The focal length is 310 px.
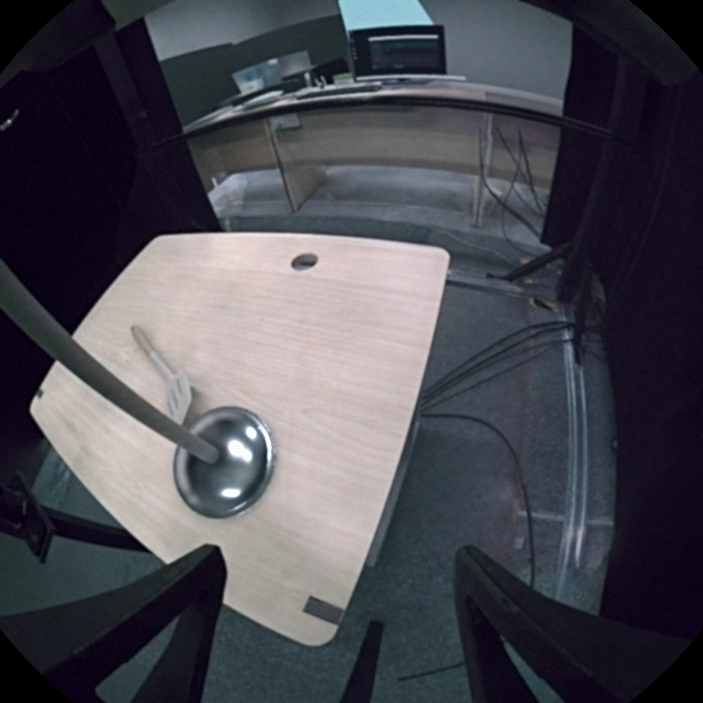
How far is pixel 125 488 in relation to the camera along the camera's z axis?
1.068 feet

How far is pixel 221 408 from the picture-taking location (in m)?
0.381

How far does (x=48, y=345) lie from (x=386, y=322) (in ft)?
1.283

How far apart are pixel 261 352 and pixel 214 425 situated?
0.125 metres

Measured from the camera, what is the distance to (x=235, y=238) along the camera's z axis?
63.4 cm

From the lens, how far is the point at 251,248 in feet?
1.957

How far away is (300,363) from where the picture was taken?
411 mm

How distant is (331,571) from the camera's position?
0.844 ft

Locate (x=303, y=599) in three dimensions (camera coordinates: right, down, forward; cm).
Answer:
(-4.9, 25.2, 24.1)

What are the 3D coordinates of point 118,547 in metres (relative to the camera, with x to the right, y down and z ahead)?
(-0.552, 0.466, 0.477)

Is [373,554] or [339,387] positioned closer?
[339,387]

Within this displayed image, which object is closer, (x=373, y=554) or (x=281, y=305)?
(x=281, y=305)

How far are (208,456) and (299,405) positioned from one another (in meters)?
0.128

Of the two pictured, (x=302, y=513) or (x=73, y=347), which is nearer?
(x=73, y=347)

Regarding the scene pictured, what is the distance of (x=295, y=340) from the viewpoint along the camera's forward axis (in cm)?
43.5

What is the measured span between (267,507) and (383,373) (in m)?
0.214

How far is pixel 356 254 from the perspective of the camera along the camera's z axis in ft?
1.750

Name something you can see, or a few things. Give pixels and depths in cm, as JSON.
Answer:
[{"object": "slotted spatula", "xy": [138, 334], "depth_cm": 47.2}, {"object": "utensil stand", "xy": [229, 469], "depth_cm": 31.7}]
